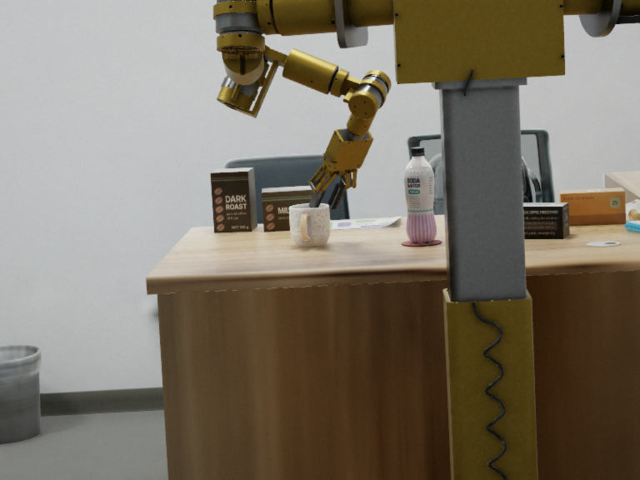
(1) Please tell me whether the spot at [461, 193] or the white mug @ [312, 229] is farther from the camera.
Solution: the white mug @ [312, 229]
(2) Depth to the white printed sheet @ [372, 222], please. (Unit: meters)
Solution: 3.81 m
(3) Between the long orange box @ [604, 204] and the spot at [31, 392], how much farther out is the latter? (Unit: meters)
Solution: 1.32 m
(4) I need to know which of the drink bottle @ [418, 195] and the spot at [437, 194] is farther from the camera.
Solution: the spot at [437, 194]
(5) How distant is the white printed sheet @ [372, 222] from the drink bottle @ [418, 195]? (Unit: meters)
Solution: 0.44 m
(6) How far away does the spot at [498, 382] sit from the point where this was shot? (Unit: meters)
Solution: 2.86 m
